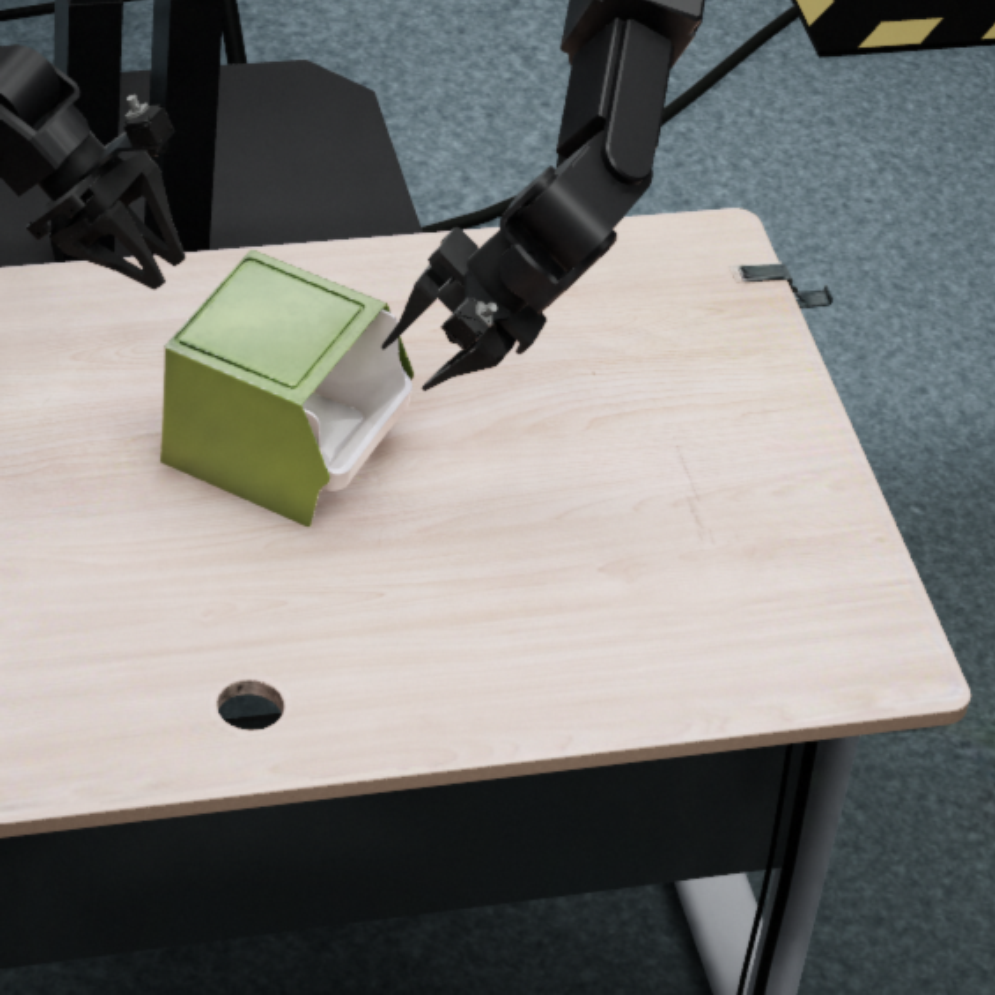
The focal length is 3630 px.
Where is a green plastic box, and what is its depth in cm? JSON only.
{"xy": [252, 360], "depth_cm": 279.5}
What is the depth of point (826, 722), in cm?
275.8
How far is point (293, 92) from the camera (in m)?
3.834
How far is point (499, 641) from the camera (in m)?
2.782
